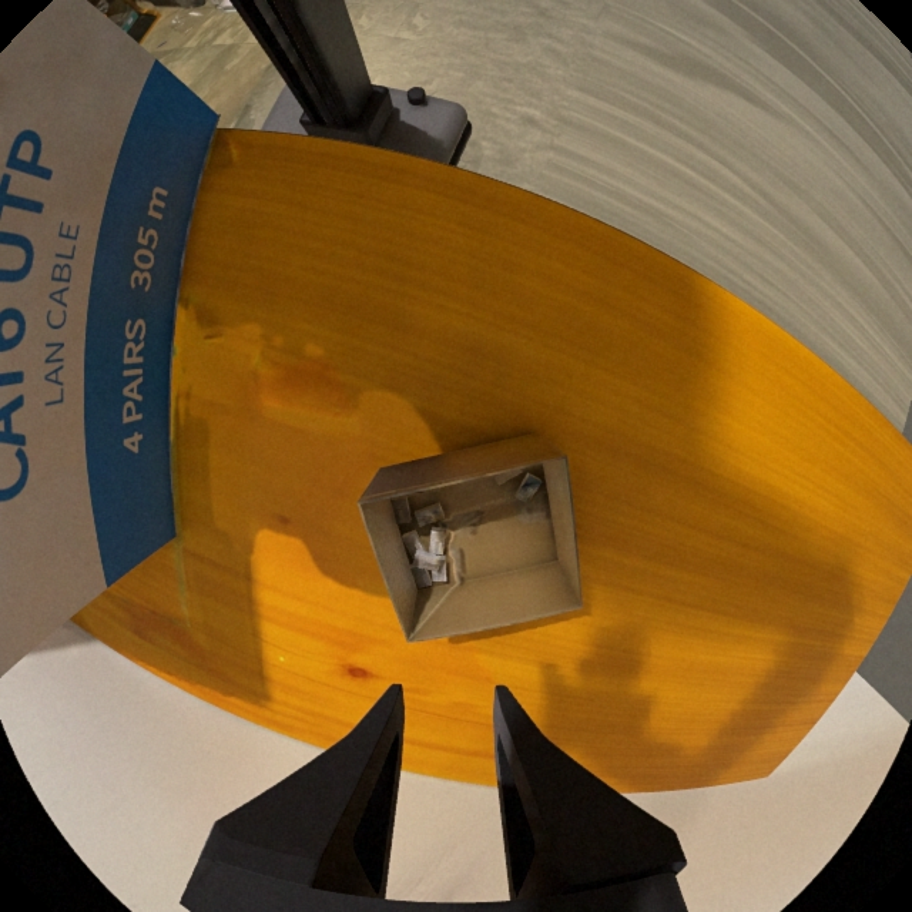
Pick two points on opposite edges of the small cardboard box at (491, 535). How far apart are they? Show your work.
Real size: about 13.4 cm
Edges: (377, 561), (574, 517)
Size in the image = sqrt((574 - 377)^2 + (561 - 517)^2) = 202 px
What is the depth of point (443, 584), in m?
0.349
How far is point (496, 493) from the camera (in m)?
0.330
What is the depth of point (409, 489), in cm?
25.3
